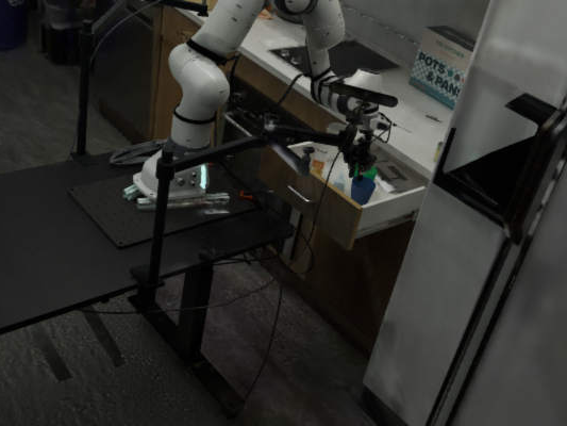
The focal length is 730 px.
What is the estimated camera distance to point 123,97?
149.49 inches

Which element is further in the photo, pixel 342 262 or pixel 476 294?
pixel 342 262

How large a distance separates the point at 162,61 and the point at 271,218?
1579mm

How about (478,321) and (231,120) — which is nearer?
(478,321)

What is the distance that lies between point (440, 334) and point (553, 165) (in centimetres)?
66.9

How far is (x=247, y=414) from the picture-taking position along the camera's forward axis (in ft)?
8.197

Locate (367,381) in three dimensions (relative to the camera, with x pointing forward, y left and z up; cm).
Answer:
(253.4, -29.0, -58.3)

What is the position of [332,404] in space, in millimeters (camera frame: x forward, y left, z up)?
(2607, -174, -678)

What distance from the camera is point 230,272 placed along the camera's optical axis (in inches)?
123.44

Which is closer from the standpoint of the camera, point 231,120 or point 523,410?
point 523,410

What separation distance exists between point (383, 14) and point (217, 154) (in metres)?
1.696

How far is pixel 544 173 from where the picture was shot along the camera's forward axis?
1797mm

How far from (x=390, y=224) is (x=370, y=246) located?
320mm

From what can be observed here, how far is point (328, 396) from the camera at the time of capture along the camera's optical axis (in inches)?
103.66

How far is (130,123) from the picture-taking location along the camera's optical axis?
381.3 centimetres

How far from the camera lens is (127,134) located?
396.0 cm

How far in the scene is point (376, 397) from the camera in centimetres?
253.7
